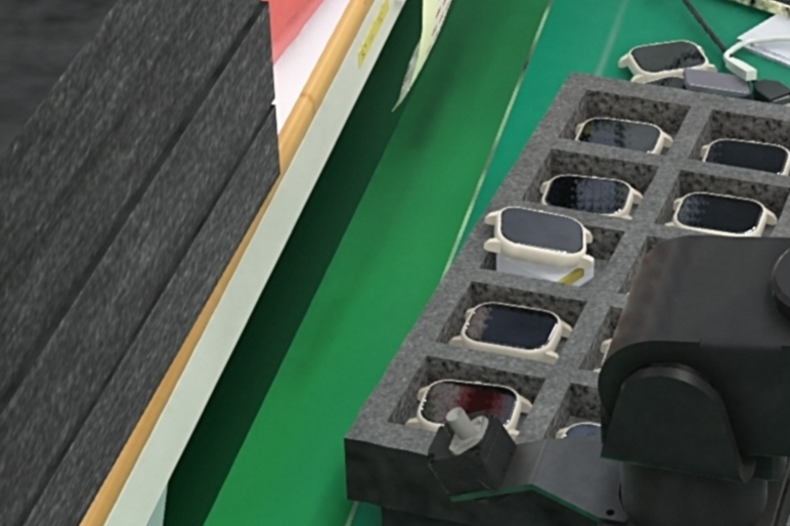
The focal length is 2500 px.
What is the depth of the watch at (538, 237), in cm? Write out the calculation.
True span ≈ 4.8 cm
Edge pixels: (494, 229), (586, 246)
Span in the image = √((586 − 494)² + (246 − 229)²) = 94 px
Distance = focal length × true span ÷ span in the image = 2500 × 4.8 ÷ 94 = 127.7 cm
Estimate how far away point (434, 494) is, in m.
1.159
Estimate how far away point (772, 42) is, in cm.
160.1
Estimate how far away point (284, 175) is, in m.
1.045
